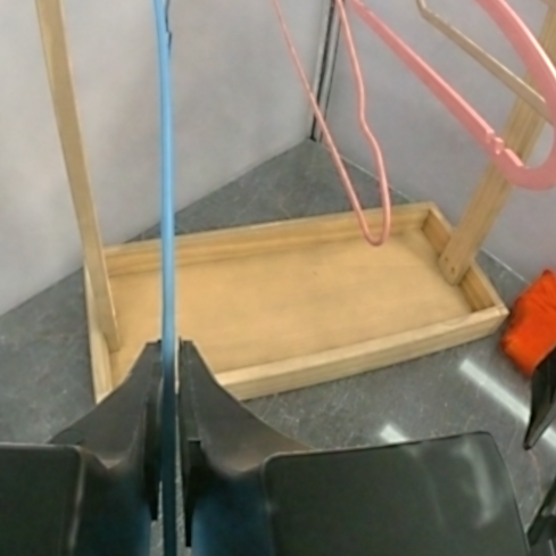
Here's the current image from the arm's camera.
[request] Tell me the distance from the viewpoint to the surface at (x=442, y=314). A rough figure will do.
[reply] About 69 cm.
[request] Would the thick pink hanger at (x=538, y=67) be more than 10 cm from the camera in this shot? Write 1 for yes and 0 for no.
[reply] 1
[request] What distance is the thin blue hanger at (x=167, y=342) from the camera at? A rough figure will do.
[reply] About 13 cm.
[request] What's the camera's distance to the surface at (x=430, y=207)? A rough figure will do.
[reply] About 77 cm.
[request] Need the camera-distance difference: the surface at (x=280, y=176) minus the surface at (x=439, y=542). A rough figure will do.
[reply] About 82 cm.
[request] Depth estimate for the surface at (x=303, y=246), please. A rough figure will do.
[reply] About 73 cm.
